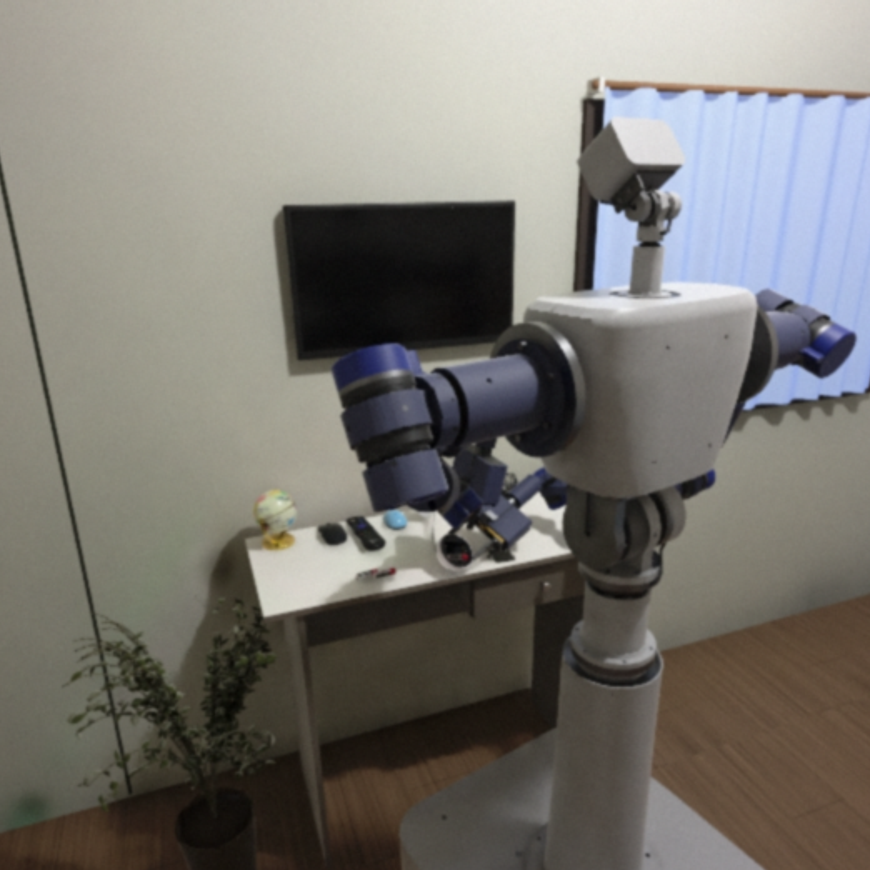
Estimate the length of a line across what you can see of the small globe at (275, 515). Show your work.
True size ≈ 14.6 cm
Edge pixels: (275, 490), (275, 549)
Size in the image = 549 − 490 = 59 px
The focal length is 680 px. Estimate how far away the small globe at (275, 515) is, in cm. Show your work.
Depth = focal length × true size / size in the image = 680 × 14.6 / 59 = 168.3 cm
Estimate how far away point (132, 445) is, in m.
1.571
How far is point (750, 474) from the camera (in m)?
2.304
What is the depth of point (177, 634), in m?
1.773
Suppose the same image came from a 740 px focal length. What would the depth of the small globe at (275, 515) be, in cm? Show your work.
Depth = focal length × true size / size in the image = 740 × 14.6 / 59 = 183.1 cm
